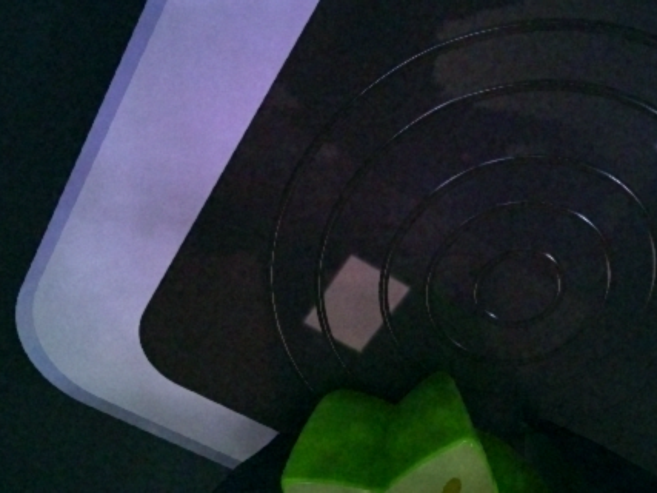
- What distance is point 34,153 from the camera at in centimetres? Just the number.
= 12.9
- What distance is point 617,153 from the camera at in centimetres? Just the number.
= 8.8
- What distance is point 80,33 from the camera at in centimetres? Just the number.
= 11.7
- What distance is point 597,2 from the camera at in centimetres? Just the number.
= 7.8
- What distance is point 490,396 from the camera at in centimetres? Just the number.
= 11.1
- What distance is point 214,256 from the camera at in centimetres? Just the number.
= 10.0
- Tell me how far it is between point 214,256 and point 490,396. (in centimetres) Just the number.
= 6.1
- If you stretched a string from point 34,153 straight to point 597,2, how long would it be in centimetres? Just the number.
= 11.7
